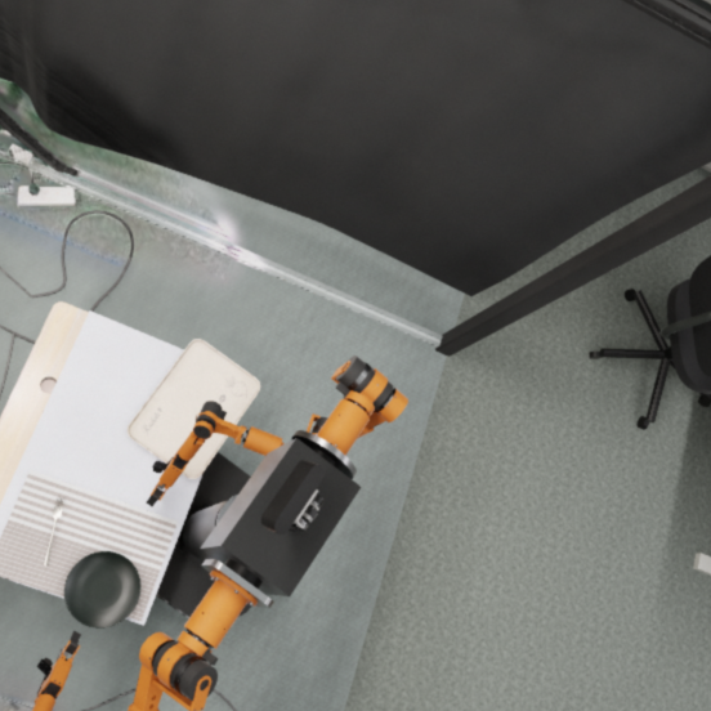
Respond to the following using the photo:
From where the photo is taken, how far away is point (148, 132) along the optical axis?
10.094ft

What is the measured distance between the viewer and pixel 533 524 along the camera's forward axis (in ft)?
12.067

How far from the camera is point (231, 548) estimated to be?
5.938 ft

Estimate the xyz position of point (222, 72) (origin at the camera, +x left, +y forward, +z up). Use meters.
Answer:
(0.391, 2.588, 0.830)

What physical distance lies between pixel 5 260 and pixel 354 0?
177.3cm

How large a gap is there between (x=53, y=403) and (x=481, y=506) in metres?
1.799

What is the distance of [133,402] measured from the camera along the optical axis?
104.59 inches

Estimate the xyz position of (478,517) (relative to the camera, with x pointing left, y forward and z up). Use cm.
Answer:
(-49.8, 360.6, -65.4)

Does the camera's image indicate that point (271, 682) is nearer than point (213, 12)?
No

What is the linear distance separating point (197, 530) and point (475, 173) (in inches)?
53.21

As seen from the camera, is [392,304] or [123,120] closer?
[123,120]

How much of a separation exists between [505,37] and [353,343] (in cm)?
172.5

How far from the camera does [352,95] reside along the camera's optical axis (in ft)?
8.230

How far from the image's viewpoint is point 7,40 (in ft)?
9.674

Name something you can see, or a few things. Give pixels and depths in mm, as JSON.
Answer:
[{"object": "striped placemat", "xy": [106, 523], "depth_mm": 2553}, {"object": "black round plate", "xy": [101, 603], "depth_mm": 2493}]

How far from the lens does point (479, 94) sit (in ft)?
7.568

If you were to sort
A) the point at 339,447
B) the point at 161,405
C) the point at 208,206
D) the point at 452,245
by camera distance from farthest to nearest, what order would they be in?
the point at 208,206 > the point at 452,245 > the point at 161,405 > the point at 339,447

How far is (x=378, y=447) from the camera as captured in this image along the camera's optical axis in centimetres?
353.2
